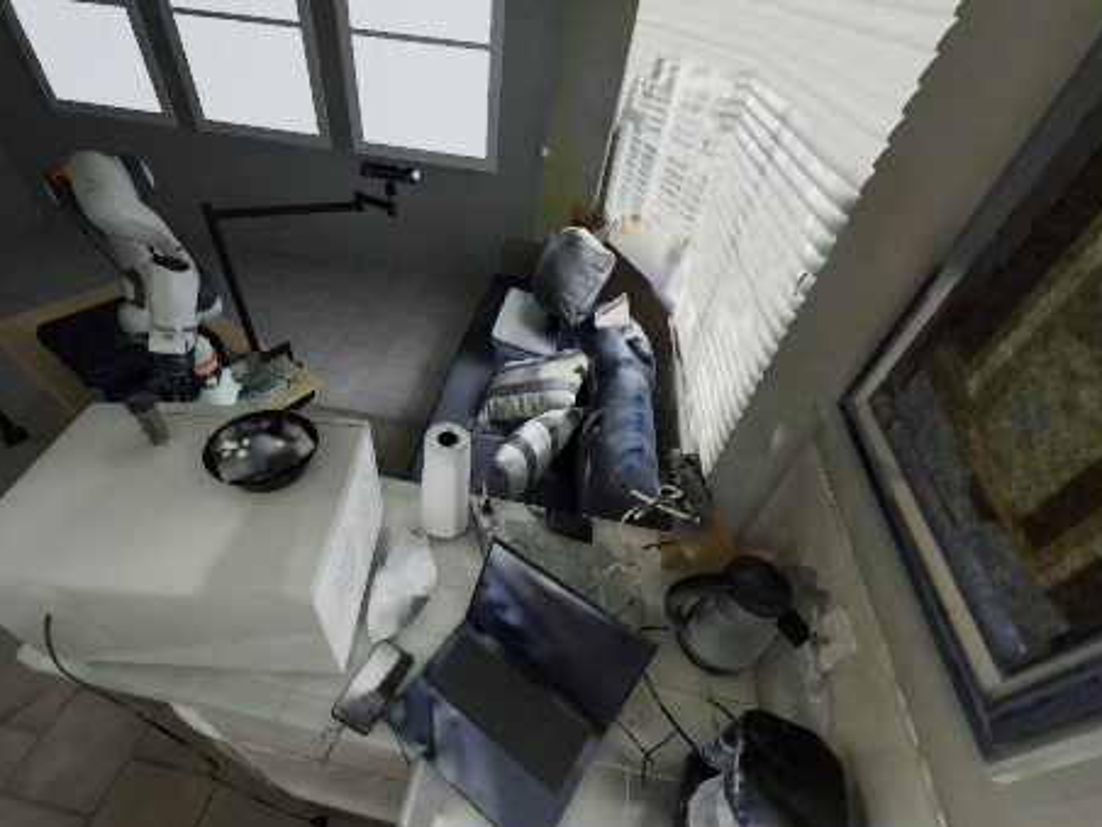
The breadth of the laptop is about 33.0 centimeters.
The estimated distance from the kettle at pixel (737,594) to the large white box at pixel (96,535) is 101.7 centimeters.
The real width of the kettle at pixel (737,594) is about 17.2 centimeters.
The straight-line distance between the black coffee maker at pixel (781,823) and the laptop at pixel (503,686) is 45.7 centimeters.
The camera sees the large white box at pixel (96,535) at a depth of 74.9 centimeters.
